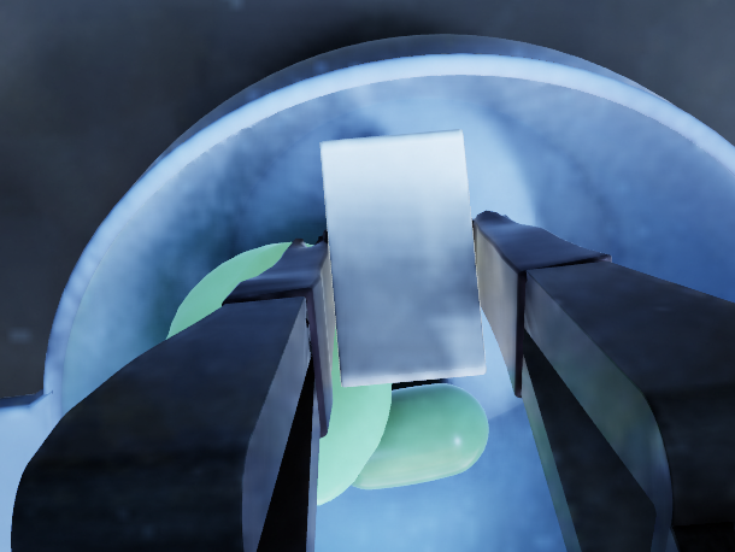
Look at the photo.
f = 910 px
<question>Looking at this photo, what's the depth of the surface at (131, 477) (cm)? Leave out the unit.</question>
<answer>7.6</answer>
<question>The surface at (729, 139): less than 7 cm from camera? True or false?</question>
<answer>false</answer>
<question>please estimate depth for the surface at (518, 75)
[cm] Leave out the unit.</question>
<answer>11.2</answer>
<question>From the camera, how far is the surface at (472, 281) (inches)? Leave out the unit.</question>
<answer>5.2</answer>
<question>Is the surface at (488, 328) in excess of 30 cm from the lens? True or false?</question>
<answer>false</answer>
